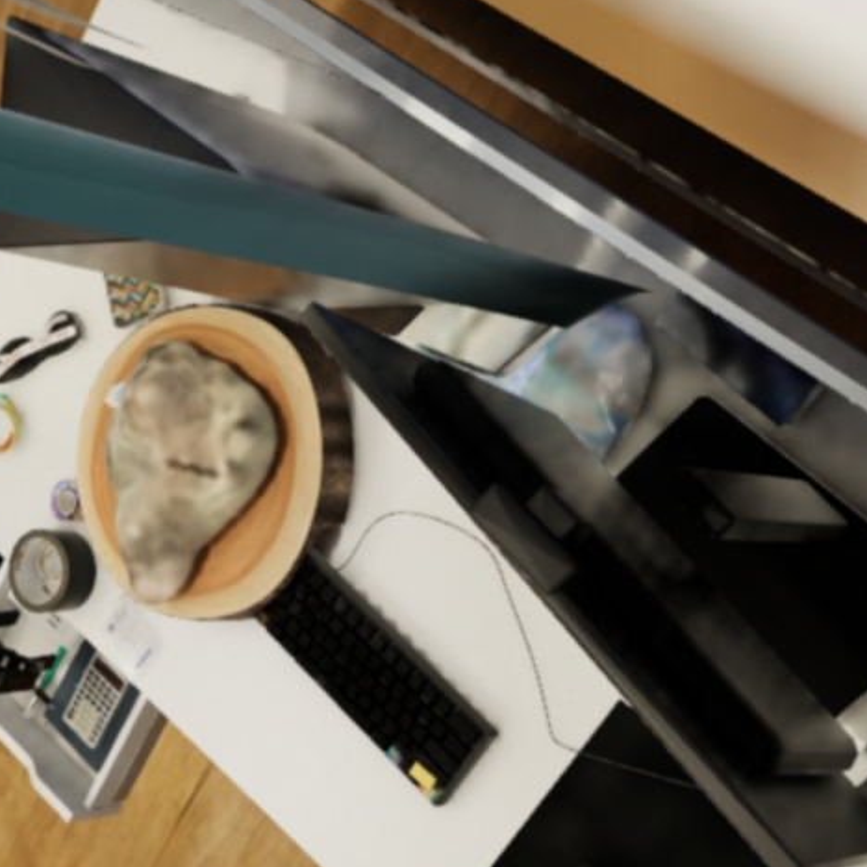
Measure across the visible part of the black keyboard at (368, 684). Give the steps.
Actual size: about 10.1 cm
Edges: (342, 711), (409, 644)
Size in pixels = sqrt((409 - 342)^2 + (711 - 644)^2) = 95 px
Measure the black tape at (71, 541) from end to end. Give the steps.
Actual size: about 10.6 cm
Edges: (9, 571), (95, 571)
Size in pixels = 95 - 9 = 86 px
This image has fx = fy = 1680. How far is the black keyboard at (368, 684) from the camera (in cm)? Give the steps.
Depth = focal length * actual size / size in pixels = 1680 * 10.1 / 95 = 178.6 cm
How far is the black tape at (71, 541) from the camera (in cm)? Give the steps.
Depth = focal length * actual size / size in pixels = 1680 * 10.6 / 86 = 207.1 cm
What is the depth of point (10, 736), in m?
2.312
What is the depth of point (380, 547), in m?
1.747
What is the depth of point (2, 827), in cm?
312.7
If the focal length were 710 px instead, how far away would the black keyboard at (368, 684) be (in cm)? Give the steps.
Depth = focal length * actual size / size in pixels = 710 * 10.1 / 95 = 75.5 cm
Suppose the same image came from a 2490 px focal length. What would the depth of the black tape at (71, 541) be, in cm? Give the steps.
Depth = focal length * actual size / size in pixels = 2490 * 10.6 / 86 = 306.9 cm
